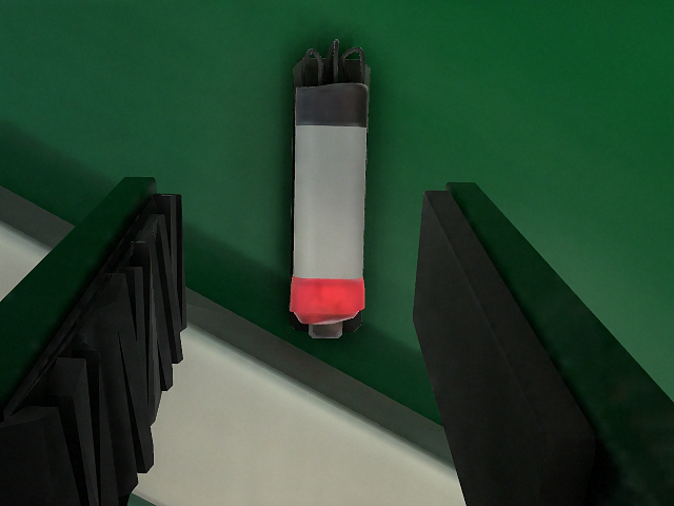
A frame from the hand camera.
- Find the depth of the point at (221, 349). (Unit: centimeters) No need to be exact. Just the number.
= 15
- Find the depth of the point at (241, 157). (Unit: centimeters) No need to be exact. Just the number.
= 17
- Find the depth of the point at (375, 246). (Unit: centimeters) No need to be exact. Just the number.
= 17
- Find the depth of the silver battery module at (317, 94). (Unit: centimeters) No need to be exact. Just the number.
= 15
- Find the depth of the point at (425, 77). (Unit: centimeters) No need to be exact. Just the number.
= 17
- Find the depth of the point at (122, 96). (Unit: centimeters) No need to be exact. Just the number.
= 16
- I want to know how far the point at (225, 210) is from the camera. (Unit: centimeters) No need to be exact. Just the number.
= 17
